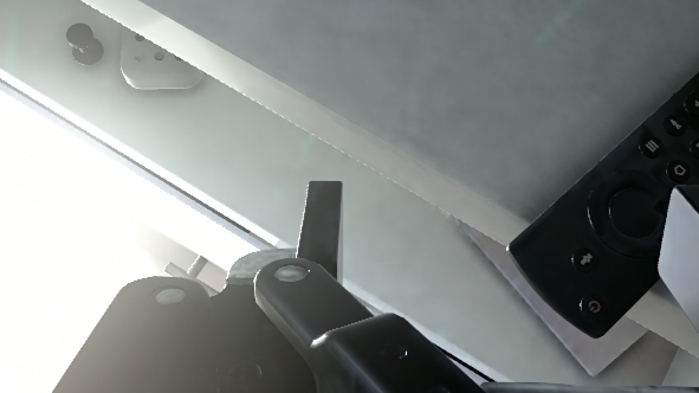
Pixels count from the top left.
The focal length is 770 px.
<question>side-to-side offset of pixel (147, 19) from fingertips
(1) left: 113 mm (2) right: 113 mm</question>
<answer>(1) left: 113 mm</answer>
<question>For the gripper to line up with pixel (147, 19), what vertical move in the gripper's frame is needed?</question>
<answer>Up: 12 mm</answer>
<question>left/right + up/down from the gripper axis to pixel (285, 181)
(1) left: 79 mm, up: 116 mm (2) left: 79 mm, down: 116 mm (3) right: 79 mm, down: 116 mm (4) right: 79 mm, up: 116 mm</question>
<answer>(2) left: 79 mm, down: 116 mm</answer>
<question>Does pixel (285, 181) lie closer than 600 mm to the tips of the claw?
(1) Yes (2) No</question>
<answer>(1) Yes</answer>
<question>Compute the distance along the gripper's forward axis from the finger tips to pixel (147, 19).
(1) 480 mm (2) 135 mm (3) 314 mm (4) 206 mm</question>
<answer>(2) 135 mm</answer>
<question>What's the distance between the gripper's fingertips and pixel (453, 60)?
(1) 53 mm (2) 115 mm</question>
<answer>(2) 115 mm</answer>
